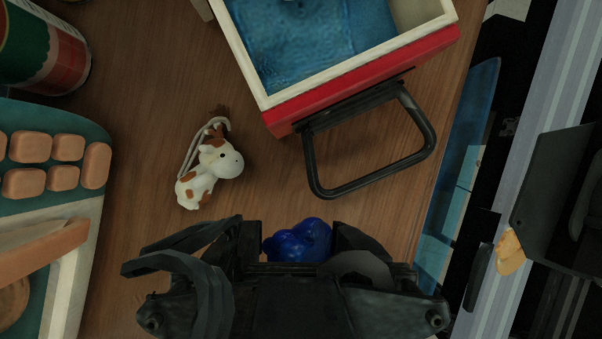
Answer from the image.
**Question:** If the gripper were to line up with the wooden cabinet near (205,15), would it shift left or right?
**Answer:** left

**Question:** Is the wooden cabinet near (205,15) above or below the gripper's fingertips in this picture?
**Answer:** above

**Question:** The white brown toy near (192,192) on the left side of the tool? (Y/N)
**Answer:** Y

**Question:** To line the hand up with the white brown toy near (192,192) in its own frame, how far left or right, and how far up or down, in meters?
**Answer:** 0.08 to the left and 0.02 up

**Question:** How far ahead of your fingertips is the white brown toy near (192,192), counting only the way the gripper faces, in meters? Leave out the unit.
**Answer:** 0.04

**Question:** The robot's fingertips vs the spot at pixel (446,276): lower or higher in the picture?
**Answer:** higher

